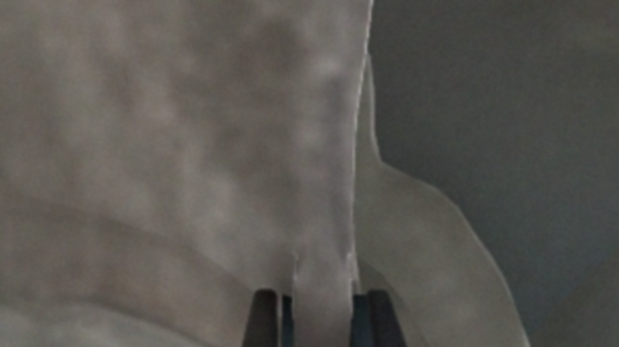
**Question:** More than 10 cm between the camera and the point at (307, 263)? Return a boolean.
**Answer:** true

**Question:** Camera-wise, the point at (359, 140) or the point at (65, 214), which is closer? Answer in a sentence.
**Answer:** From the camera's viewpoint, the closer of the point at (359, 140) and the point at (65, 214) is the point at (65, 214).

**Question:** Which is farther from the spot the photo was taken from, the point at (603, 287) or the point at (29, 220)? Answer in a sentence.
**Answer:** Out of the point at (603, 287) and the point at (29, 220), the one further from the camera is the point at (603, 287).

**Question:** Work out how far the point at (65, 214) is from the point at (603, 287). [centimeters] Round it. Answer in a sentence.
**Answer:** Going straight from the point at (65, 214) to the point at (603, 287) covers 15 cm.

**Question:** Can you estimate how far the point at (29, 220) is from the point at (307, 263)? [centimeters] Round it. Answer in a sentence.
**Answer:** The distance of the point at (307, 263) from the point at (29, 220) is about 7 cm.

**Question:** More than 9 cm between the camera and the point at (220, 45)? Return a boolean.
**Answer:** true

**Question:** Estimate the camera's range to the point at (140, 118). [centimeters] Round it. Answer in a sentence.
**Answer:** The distance from the camera to the point at (140, 118) comes out to 17 cm.

